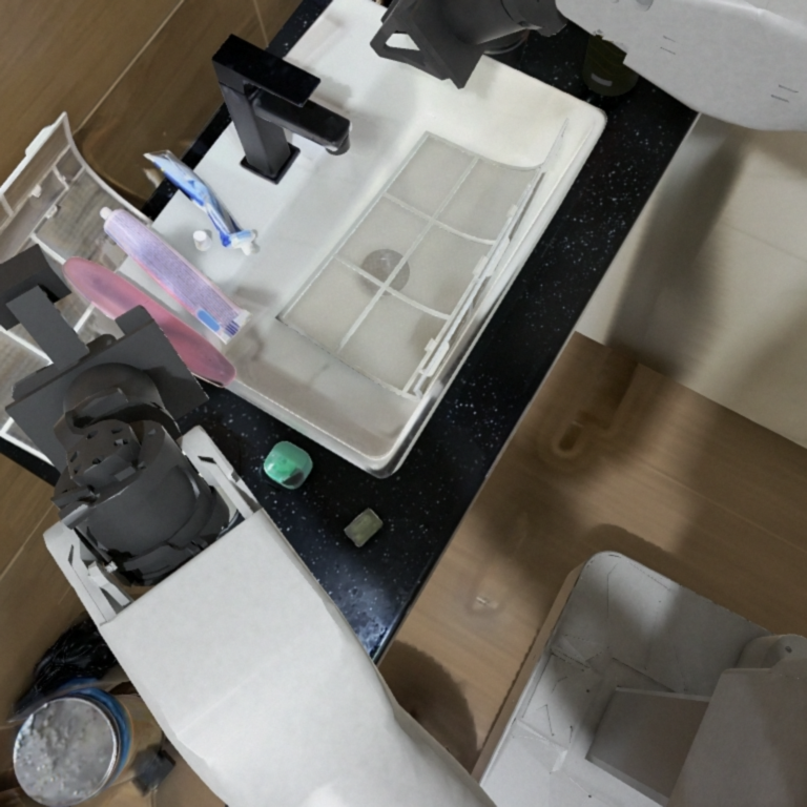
<question>More than 6.2 centimeters wide: is that true of the lilac toothpaste tube at 214,308?</question>
<answer>nope</answer>
<question>need distance the blue toothpaste tube at 242,240 to the round container at 91,750</question>
<answer>92.9 centimeters</answer>
<question>Tell me the distance from the viewpoint to the lilac toothpaste tube at 214,308.</question>
<answer>73.8 centimeters</answer>
<question>How long is it, the lilac toothpaste tube at 214,308?</question>
<answer>17.4 centimeters</answer>
<question>Depth to the white mesh filter at 477,203, please.</question>
<answer>86.2 centimeters</answer>
